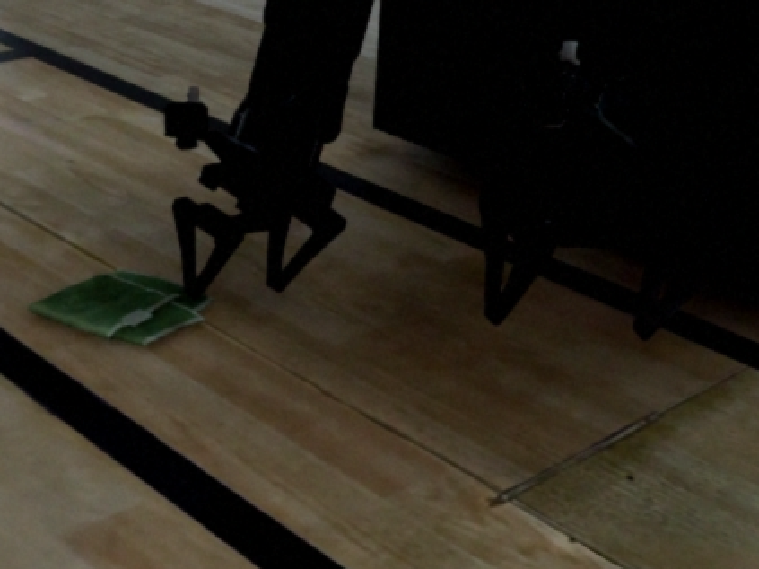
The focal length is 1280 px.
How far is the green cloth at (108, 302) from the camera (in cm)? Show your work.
Actual span ≈ 12.6 cm
Edges: (54, 293), (204, 320)
Span in the image = √((204 - 54)² + (320 - 293)²) = 152 px
Depth = focal length · actual span / span in the image = 1280 · 12.6 / 152 = 106.1 cm
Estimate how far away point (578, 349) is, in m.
1.007
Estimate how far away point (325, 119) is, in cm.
102.2
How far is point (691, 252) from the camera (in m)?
0.721
